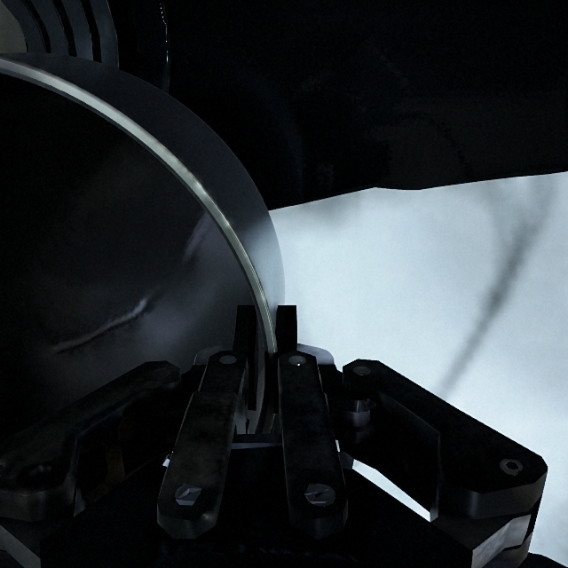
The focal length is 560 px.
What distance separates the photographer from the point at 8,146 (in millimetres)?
235

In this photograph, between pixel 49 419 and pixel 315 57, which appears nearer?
pixel 49 419

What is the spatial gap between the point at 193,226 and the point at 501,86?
0.153m

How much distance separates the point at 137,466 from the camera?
0.504ft

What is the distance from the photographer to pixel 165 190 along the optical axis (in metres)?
0.237

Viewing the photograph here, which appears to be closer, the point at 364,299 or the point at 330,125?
the point at 330,125

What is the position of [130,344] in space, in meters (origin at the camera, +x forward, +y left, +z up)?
(0.269, 0.074, -0.029)

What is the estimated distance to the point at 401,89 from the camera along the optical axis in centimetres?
25.7

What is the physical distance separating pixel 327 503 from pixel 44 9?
239 mm

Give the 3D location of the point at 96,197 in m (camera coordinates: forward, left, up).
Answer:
(0.241, 0.081, 0.037)

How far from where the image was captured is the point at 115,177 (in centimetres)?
23.6

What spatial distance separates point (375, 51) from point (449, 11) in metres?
0.035

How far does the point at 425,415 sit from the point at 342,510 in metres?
0.042

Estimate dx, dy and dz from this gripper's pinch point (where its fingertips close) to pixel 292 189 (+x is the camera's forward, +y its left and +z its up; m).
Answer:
(0.072, -0.011, 0.064)

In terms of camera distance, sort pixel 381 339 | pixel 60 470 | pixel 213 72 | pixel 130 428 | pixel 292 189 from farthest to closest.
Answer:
1. pixel 381 339
2. pixel 292 189
3. pixel 213 72
4. pixel 130 428
5. pixel 60 470

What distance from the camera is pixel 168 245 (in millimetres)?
247

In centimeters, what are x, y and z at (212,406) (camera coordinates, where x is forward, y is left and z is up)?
(13.5, 1.7, -3.0)

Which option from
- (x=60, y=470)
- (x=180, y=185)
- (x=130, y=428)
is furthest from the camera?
(x=180, y=185)

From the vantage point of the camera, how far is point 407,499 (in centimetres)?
36.0

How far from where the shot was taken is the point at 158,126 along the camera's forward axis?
0.168 m

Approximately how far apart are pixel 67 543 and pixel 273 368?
78 millimetres

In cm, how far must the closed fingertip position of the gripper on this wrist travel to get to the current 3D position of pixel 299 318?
10.1

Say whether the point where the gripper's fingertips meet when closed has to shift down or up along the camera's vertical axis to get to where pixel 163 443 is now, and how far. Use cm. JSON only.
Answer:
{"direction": "down", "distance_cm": 2.9}

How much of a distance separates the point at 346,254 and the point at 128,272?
0.110 m

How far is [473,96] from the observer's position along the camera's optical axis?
0.840 ft

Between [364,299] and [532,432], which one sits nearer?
[364,299]

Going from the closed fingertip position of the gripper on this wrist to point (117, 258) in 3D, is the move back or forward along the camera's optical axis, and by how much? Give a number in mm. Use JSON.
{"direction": "forward", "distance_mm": 42}
